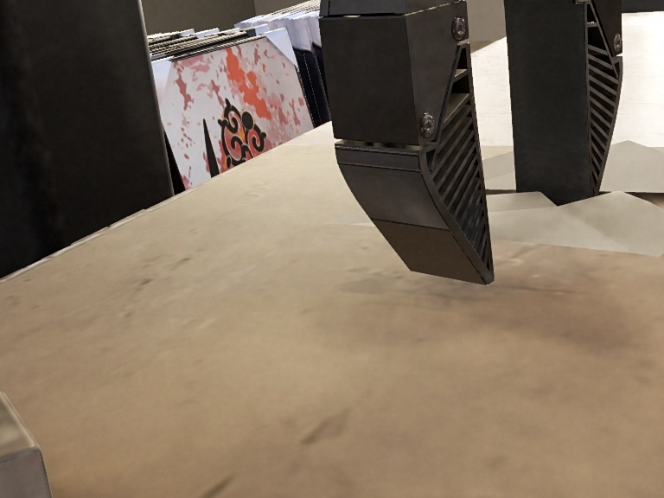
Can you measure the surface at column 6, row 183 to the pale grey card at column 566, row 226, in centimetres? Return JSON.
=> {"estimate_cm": 46.2}
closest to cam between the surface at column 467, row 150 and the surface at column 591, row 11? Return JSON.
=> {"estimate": "surface at column 467, row 150"}
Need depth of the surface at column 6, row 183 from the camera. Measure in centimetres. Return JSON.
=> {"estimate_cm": 61.6}
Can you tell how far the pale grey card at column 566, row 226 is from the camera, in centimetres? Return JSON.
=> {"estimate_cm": 24.6}
